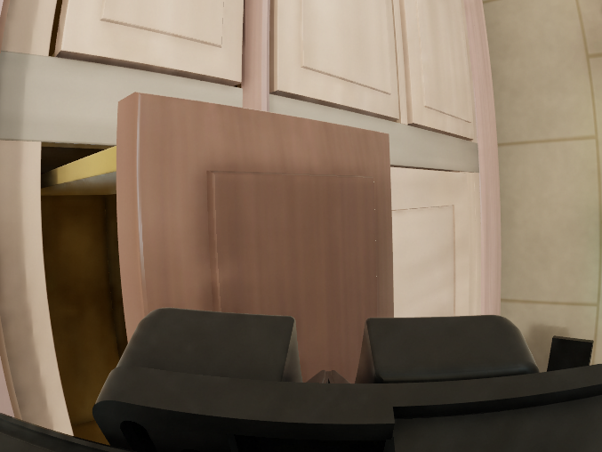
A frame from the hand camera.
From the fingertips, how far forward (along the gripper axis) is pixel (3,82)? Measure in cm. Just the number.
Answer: 9.5
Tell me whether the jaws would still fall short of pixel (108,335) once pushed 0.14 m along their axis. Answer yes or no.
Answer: Yes.
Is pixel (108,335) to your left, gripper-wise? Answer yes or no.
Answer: Yes.
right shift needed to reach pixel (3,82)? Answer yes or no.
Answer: No.
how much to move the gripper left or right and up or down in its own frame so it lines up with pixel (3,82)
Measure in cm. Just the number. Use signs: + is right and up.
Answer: -19.4, 10.6
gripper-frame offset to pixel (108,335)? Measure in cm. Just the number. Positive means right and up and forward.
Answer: -29.2, -23.9, 24.3
